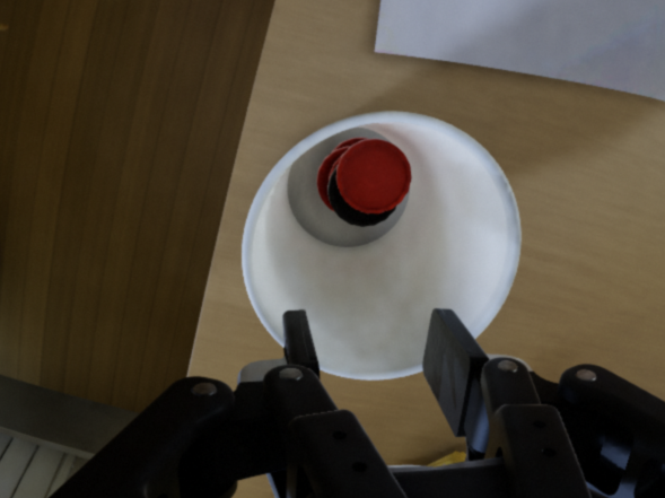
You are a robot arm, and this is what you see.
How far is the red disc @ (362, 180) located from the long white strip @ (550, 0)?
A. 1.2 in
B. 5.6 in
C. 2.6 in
B.
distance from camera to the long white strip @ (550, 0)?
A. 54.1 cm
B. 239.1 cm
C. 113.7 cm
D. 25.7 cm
D.
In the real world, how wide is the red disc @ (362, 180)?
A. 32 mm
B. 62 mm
A.
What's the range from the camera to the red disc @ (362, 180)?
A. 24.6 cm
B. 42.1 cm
A.
